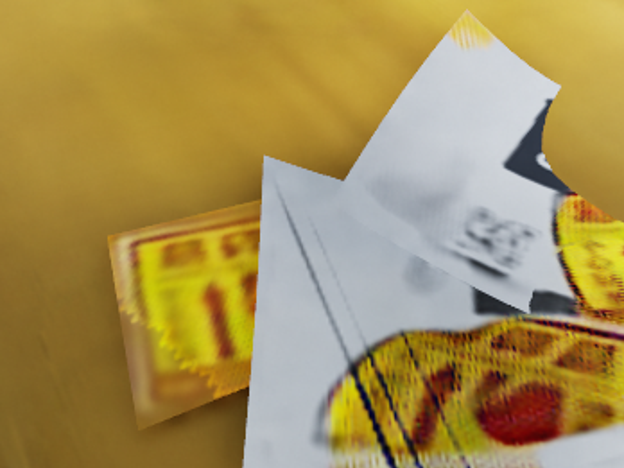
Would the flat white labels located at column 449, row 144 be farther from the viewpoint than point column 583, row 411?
Yes
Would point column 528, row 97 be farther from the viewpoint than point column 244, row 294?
Yes
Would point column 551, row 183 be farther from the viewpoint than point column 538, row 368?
Yes
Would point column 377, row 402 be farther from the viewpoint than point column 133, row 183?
No
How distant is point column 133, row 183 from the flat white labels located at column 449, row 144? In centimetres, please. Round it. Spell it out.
Eight centimetres
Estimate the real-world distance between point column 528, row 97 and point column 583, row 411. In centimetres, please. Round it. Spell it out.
Eleven centimetres
